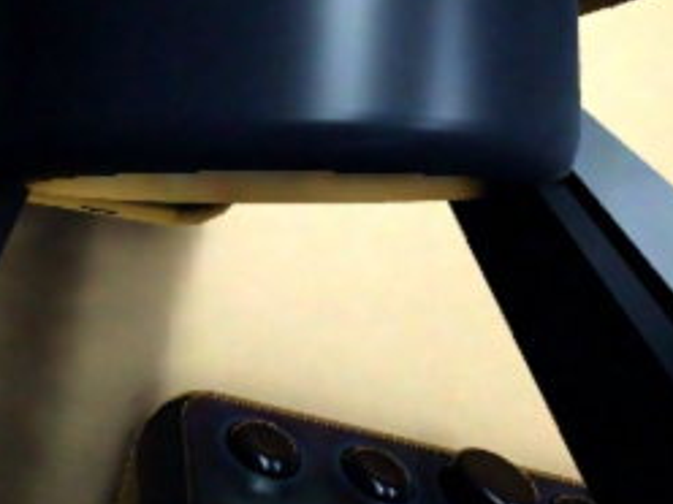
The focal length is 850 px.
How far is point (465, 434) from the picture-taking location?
0.31 meters

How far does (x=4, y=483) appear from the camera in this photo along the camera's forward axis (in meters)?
0.25

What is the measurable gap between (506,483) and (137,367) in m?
0.11

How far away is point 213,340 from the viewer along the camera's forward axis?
0.889ft

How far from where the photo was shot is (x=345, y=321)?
0.29m

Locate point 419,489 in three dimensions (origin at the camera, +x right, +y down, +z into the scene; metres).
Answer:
(0.023, 0.068, 0.259)

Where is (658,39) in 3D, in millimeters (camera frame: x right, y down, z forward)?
(116, -79, 328)

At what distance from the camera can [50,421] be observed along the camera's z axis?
0.25m

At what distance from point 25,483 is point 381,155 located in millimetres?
240

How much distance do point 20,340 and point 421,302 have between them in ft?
0.43

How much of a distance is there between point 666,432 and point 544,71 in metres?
0.02

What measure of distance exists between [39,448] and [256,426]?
68 millimetres

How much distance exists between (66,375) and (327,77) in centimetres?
23.2

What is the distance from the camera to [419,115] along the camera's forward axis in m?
0.04

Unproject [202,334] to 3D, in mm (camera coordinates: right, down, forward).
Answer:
(-43, 26, 270)

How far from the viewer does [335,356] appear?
28.7cm

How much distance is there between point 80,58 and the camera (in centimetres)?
4.5

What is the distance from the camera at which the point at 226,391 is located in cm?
27.4
